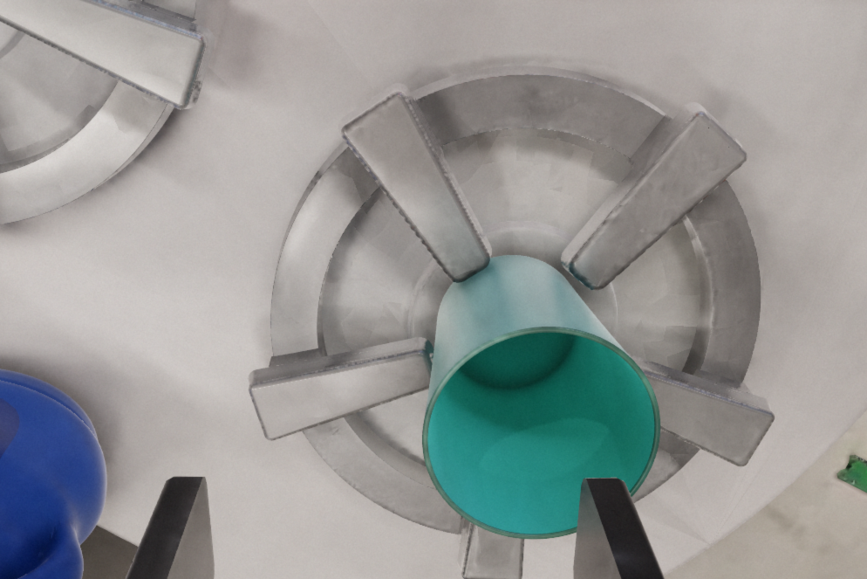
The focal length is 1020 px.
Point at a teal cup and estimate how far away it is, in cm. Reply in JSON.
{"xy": [570, 396], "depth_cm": 25.8}
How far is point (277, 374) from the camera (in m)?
0.266
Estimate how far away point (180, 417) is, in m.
0.297
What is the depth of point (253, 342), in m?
0.286
